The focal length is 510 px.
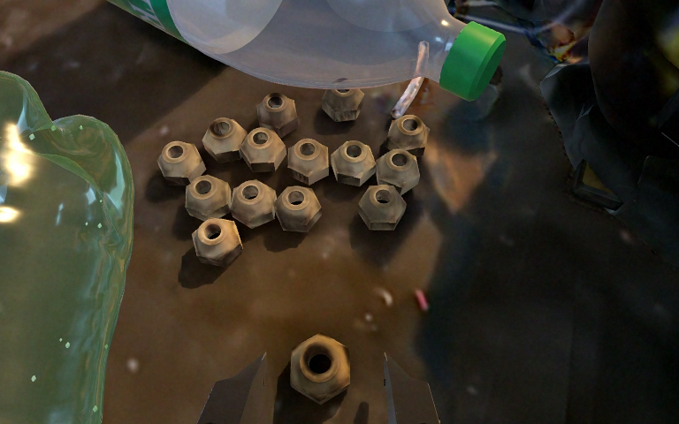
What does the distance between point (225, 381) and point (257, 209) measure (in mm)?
89

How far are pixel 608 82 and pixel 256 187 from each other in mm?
166

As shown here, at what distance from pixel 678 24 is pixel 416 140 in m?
0.116

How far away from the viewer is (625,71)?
0.697 ft

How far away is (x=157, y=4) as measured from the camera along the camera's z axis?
0.781ft

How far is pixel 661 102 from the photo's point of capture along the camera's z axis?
7.94 inches

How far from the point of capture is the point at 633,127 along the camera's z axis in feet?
0.725

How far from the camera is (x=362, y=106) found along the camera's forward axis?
0.280 metres

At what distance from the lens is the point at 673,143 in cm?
20.8

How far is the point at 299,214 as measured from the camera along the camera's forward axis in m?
0.235

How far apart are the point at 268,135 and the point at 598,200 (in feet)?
0.559

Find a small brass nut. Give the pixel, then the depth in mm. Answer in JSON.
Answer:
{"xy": [370, 208], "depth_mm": 237}

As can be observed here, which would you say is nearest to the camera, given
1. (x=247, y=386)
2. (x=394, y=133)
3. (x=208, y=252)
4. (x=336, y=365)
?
(x=247, y=386)

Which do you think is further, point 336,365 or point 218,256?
point 218,256

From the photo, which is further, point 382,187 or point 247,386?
point 382,187

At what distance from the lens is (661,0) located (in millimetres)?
182

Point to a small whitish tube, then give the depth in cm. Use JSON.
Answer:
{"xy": [399, 112], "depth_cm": 27.3}

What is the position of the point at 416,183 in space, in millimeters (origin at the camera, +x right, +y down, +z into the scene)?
(39, -15, 256)

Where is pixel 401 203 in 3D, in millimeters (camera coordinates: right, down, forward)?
(30, -4, 241)
